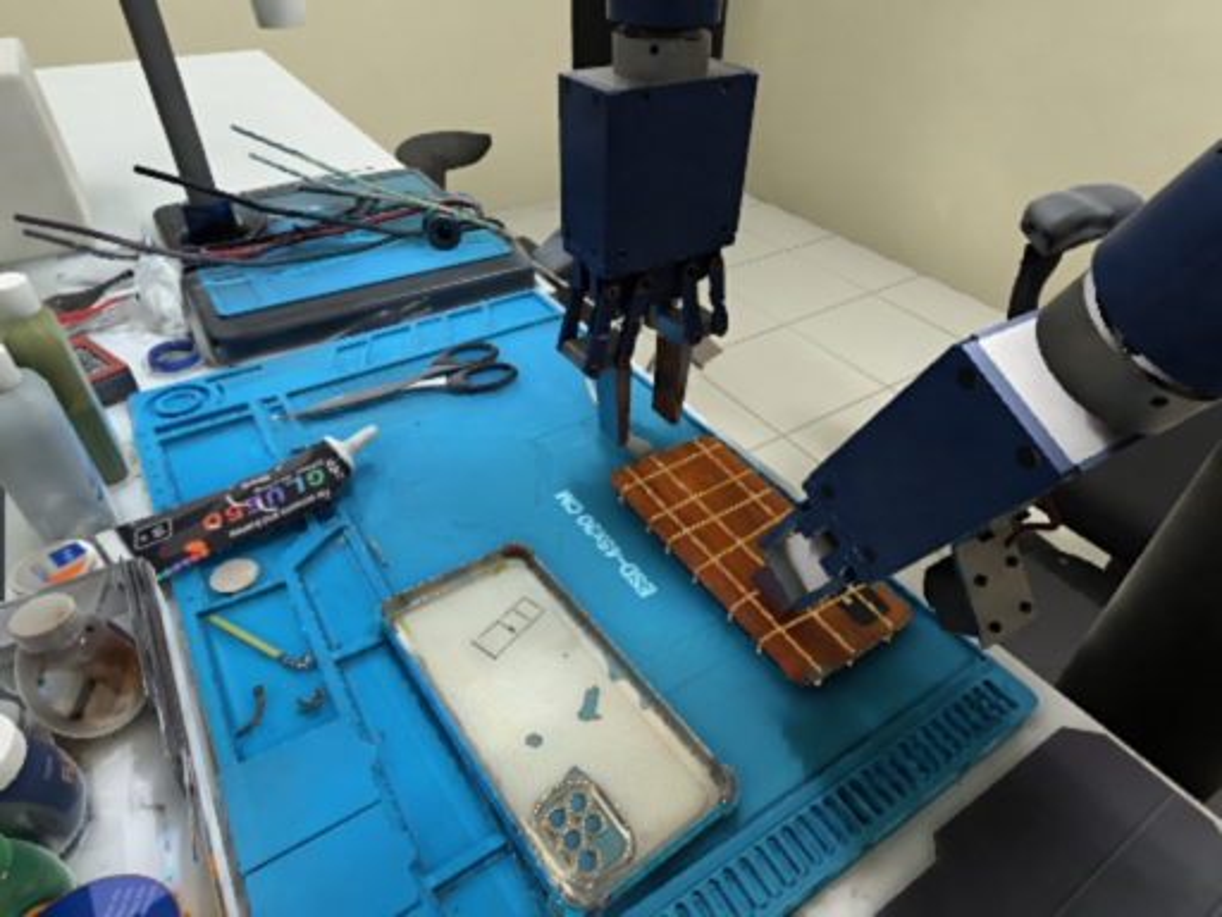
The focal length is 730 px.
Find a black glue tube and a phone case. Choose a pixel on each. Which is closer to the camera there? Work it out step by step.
Black glue tube: at (199, 538), depth ≈ 38.0 cm
Phone case: at (607, 815), depth ≈ 28.1 cm
Depths: 28.1 < 38.0
Closer: phone case
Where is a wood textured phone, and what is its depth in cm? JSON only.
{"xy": [750, 517], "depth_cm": 39.8}
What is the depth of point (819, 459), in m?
1.770
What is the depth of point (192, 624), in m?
0.347
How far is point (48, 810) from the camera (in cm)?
25.4
